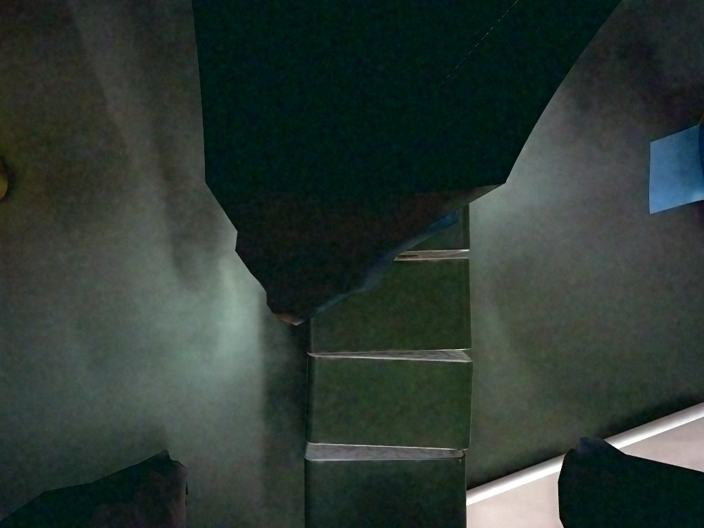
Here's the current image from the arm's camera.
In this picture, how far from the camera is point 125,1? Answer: 12.5 centimetres
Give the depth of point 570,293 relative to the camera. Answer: 12.5 centimetres
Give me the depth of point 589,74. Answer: 12.6 centimetres
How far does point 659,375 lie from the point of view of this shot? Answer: 12.5 centimetres
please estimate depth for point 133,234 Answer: 12.4 centimetres
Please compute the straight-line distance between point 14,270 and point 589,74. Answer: 19.0 centimetres
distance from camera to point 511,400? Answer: 12.5 centimetres
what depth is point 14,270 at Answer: 12.4 centimetres
